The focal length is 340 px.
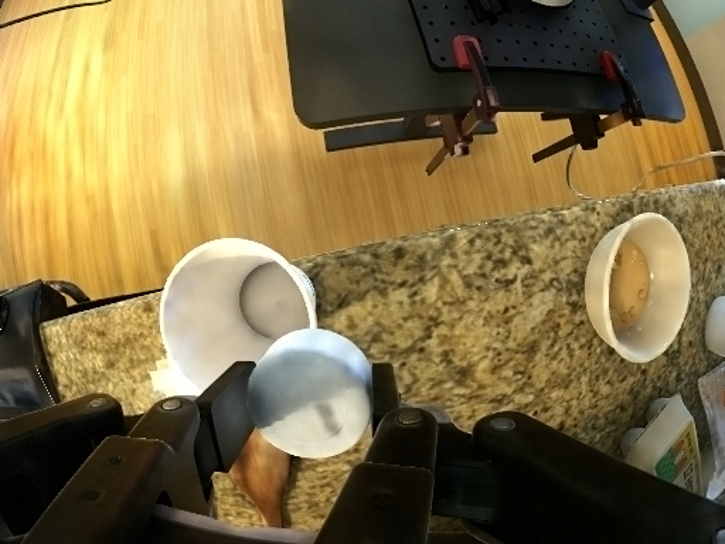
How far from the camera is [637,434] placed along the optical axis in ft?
0.85

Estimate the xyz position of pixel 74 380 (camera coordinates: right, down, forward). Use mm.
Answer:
(-327, 123, 268)

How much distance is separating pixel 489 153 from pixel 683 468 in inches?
44.56

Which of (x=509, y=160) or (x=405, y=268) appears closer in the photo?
(x=405, y=268)

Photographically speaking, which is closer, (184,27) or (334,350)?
(334,350)

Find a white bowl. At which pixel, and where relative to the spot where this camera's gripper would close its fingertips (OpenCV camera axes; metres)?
(660, 322), offset (0.309, 0.010, 0.126)

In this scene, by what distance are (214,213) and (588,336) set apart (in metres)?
1.16

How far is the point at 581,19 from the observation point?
294mm

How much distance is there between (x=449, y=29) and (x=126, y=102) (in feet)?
4.76

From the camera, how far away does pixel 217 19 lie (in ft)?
3.52

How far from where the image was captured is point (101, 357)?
26.8cm

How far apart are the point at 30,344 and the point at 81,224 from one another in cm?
123.6

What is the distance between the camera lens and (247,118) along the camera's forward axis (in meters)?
1.10

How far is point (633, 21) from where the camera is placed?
0.31 meters

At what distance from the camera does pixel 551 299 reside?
274 millimetres

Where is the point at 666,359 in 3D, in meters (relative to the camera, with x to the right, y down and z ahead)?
(0.372, 0.107, 0.282)

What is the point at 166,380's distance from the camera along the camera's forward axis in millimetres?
270

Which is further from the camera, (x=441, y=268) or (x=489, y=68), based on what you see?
(x=489, y=68)
